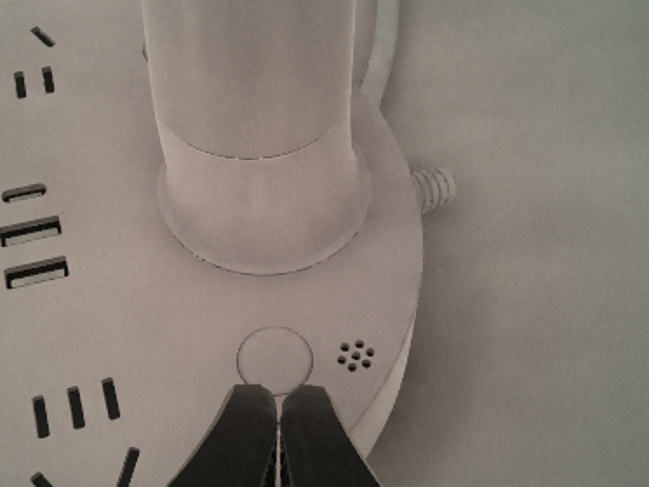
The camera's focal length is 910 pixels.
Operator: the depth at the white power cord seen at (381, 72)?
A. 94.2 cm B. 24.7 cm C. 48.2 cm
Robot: B. 24.7 cm
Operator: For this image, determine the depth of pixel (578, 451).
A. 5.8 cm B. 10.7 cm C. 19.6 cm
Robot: C. 19.6 cm
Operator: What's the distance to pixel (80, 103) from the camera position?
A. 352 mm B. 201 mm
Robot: B. 201 mm
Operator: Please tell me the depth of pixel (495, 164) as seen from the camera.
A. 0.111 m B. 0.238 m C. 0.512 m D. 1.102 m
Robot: B. 0.238 m
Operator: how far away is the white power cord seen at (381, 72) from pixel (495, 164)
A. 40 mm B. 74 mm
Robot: A. 40 mm
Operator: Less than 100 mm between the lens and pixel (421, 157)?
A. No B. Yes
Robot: A. No
